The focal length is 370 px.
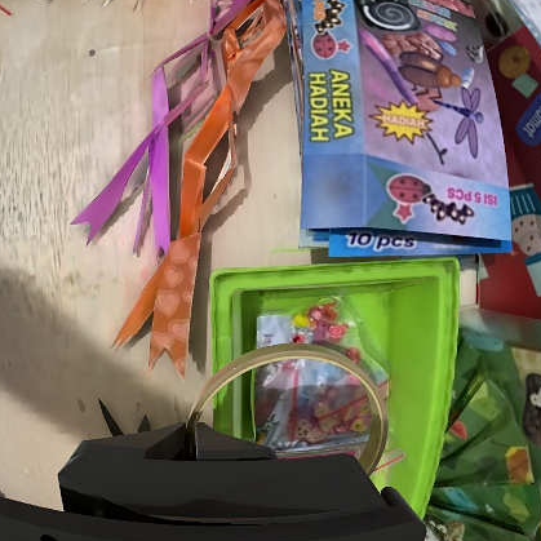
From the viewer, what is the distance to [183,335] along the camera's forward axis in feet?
0.71

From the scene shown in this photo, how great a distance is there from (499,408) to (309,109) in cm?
20.0

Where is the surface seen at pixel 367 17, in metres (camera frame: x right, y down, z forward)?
(0.063, -0.145, 0.178)

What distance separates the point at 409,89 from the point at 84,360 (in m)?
0.27

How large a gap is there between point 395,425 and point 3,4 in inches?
18.88

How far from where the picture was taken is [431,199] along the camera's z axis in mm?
180

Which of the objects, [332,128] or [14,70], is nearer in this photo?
[332,128]

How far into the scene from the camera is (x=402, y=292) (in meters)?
0.25

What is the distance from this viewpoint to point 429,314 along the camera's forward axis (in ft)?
0.73

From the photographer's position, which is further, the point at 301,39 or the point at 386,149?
the point at 301,39

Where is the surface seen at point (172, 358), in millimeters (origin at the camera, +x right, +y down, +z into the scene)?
(-58, 54, 214)

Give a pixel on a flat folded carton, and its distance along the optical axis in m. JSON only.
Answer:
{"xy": [363, 5], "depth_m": 0.177}

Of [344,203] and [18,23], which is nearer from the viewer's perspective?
[344,203]

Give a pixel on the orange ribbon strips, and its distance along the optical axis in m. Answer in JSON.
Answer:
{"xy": [173, 278], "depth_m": 0.216}

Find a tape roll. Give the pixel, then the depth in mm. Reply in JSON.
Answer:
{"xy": [244, 360], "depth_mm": 143}

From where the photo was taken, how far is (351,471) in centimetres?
7.4

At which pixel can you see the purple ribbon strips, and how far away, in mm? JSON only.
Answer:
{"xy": [102, 202], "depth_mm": 215}

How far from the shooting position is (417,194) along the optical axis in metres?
0.18

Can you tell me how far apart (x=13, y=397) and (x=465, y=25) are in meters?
0.43

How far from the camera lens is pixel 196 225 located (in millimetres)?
228

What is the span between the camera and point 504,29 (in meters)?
0.20
